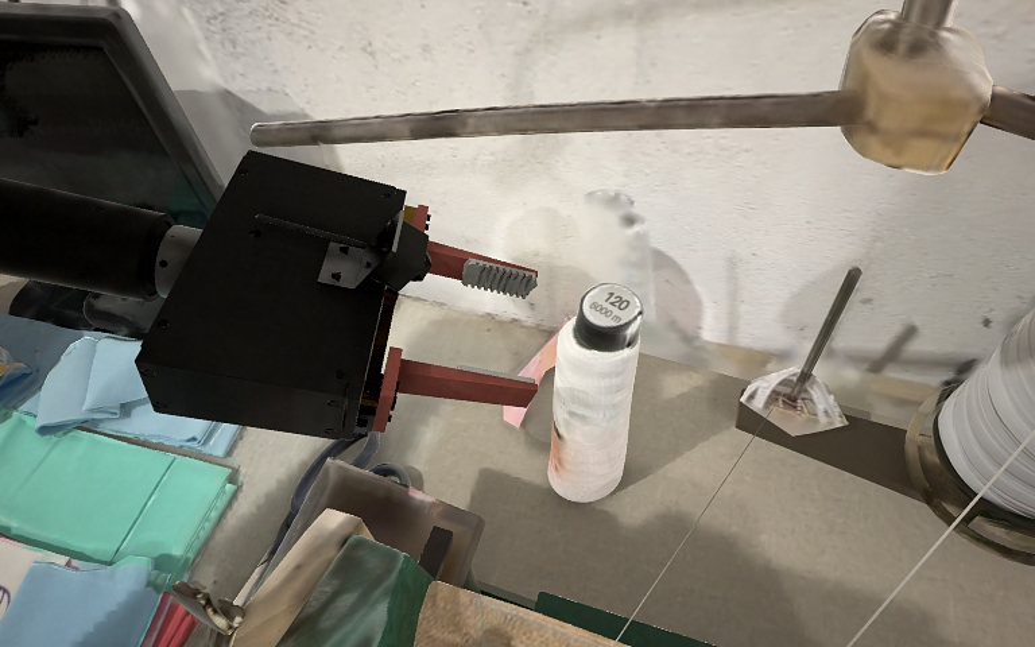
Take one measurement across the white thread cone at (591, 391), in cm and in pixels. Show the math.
True size ≈ 4.8 cm
Endpoints: (554, 387), (631, 397)
Apparent size = sqrt((631 - 554)^2 + (397 - 387)^2) = 78 px
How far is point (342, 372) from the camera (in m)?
0.243
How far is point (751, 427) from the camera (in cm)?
42.7
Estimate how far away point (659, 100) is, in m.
0.129
